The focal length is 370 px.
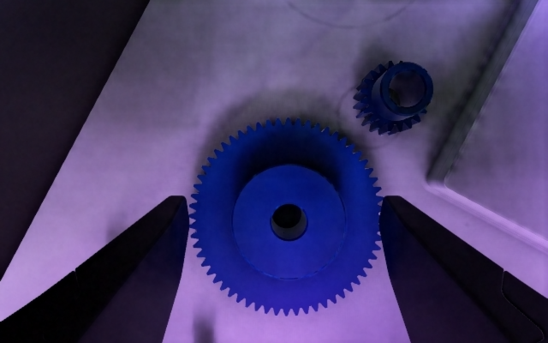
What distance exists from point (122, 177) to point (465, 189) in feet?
0.364

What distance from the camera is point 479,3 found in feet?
0.418

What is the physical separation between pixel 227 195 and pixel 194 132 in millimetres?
26

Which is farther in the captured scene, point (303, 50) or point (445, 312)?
point (303, 50)

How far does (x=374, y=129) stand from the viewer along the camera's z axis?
0.396ft

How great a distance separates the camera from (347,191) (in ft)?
0.385

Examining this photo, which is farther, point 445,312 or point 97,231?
point 97,231

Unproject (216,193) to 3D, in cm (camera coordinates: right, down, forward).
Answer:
(-1.8, 0.7, 11.7)

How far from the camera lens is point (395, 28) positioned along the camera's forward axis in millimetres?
127

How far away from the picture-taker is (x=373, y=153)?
127 millimetres

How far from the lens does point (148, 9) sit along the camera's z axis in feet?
0.417

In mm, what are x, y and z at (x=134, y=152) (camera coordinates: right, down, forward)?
(-48, -7, 127)

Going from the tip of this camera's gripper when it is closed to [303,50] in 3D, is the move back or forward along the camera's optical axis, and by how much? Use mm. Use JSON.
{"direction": "forward", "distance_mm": 25}

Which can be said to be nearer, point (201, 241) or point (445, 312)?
point (445, 312)

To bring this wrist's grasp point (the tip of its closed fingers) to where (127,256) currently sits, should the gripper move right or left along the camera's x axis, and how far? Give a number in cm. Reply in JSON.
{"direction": "left", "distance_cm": 3.1}

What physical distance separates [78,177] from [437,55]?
0.130 metres

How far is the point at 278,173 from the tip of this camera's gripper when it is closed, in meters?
0.011

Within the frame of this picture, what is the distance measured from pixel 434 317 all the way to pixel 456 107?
0.080 meters

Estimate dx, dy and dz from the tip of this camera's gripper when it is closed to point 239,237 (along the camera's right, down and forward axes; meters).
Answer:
(-0.013, 0.008, 0.004)

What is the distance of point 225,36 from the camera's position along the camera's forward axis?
12.7 centimetres

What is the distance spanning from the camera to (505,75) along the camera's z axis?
4.48 inches

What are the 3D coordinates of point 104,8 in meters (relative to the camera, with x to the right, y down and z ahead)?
(-0.061, -0.059, 0.133)

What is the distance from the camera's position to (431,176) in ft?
0.403

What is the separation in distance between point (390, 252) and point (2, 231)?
13.3 centimetres
